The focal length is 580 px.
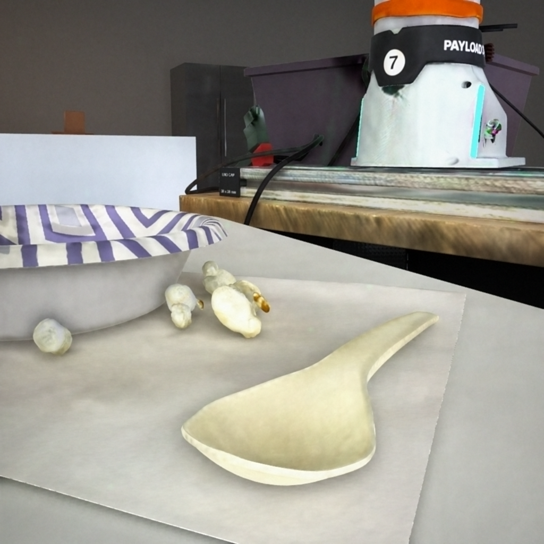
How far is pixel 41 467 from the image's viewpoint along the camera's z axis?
0.118m

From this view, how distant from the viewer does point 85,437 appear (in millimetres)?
131

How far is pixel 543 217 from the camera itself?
0.492m

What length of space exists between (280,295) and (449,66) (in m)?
0.431

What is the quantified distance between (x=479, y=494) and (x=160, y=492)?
0.203 feet

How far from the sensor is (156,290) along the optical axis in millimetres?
216

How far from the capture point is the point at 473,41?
590mm

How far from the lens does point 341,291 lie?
0.258 m

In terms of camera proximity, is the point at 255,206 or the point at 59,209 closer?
the point at 59,209

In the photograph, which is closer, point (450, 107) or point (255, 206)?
point (450, 107)

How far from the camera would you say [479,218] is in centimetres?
54.1

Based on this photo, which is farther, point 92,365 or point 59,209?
point 59,209

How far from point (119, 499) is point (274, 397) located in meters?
0.042

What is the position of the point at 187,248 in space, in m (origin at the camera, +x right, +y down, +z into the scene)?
(-0.029, -0.008, 0.197)

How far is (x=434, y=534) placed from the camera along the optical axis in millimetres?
101

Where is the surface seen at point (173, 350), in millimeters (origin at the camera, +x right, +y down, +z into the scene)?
(-32, 26, 188)

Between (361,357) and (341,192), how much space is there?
0.517 metres
